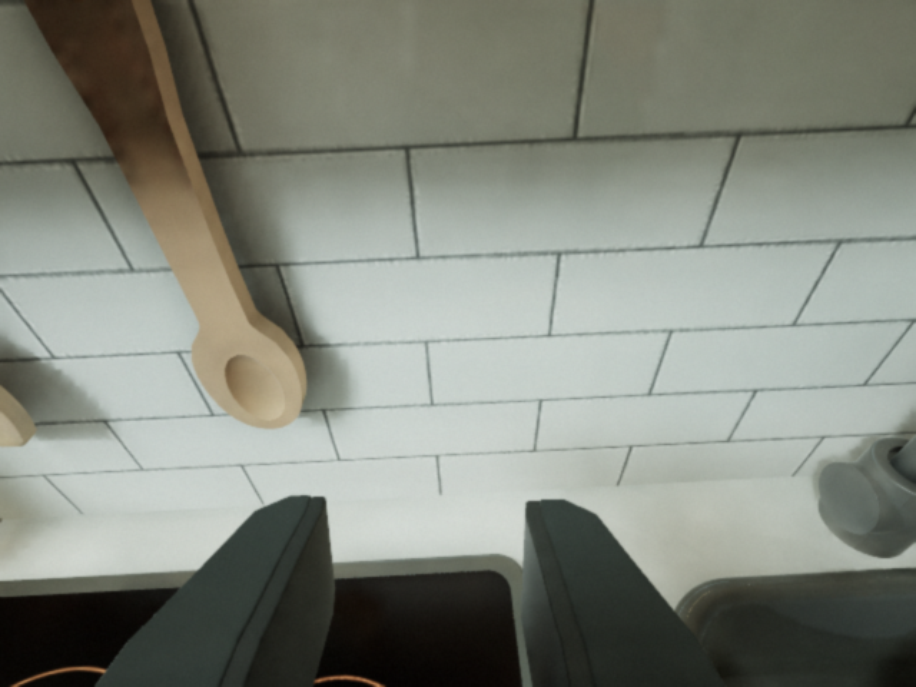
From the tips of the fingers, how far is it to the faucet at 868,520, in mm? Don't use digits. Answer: Two hundred twenty-seven millimetres
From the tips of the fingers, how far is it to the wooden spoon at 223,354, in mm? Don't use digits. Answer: One hundred eight millimetres
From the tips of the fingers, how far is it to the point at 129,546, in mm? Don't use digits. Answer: Two hundred thirty-four millimetres
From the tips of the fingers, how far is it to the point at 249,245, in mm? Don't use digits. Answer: One hundred seventeen millimetres
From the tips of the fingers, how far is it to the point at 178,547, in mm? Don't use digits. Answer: Two hundred fifteen millimetres
